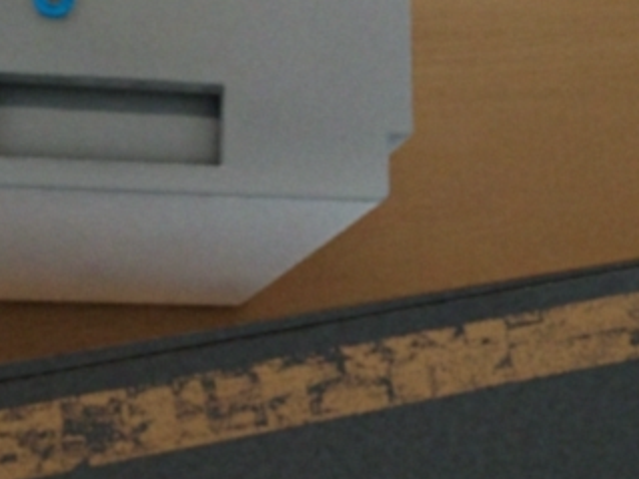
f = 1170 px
Q1. The toy fridge seen at <243, 151> or the point at <549, 13>, farther from camera?
A. the toy fridge seen at <243, 151>
B. the point at <549, 13>
A1. B

Q2. The point at <199, 317> or the point at <69, 33>, farther from camera?
A. the point at <199, 317>
B. the point at <69, 33>
A2. A

Q3. The point at <295, 171> or the point at <623, 187>, farther from camera?
A. the point at <295, 171>
B. the point at <623, 187>
A3. B

Q4. Work out how far the point at <125, 195> is from the camera's viewpoint.
A. 70.7 inches
B. 27.5 inches
C. 44.1 inches
A4. B

Q5. If I'm looking through this camera, how far away is the point at <309, 45>?
A. 20.3 inches
B. 28.7 inches
A5. B

Q6. Could you work out the distance between the toy fridge seen at <243, 151> and the point at <125, 195>?
A. 5.8 inches
B. 0.8 inches
C. 1.5 inches
D. 3.0 inches
A6. D

